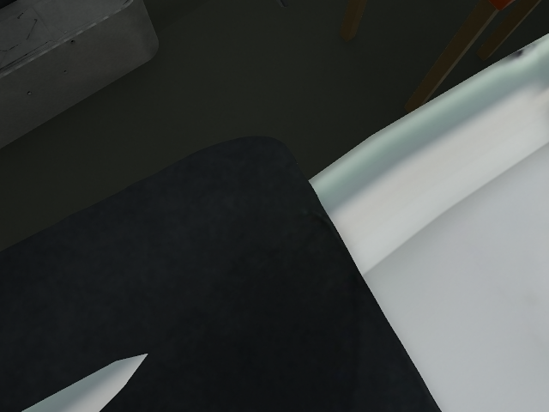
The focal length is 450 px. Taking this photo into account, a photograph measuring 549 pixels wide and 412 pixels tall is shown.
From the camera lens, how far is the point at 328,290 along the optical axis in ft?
0.84

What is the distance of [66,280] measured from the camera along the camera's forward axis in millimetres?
248

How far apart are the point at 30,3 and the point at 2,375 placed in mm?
836

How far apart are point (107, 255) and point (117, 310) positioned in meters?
0.03

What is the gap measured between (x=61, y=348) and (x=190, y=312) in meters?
0.07

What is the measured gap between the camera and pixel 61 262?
0.25 m

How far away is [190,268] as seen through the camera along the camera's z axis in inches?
9.88

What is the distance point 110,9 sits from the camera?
852 millimetres

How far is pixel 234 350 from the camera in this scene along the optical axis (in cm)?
24.8

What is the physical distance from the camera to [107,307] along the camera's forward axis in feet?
0.81

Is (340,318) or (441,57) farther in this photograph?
(441,57)

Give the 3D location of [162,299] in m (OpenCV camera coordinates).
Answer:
(-0.061, 0.052, 0.247)

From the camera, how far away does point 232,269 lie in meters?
0.25

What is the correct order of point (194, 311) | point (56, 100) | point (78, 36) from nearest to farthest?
point (194, 311) → point (78, 36) → point (56, 100)

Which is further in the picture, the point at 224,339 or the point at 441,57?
the point at 441,57

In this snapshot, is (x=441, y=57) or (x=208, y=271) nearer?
(x=208, y=271)

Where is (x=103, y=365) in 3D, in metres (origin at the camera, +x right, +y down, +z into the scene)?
(-0.091, 0.085, 0.240)

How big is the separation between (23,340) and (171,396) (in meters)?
0.08

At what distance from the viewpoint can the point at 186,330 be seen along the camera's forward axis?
24.6 cm

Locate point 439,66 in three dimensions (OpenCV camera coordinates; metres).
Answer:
(0.330, -0.279, 0.882)

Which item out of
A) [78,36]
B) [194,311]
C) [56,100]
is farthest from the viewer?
[56,100]

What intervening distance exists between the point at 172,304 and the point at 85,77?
2.786 ft

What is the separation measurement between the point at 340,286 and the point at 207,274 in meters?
0.08
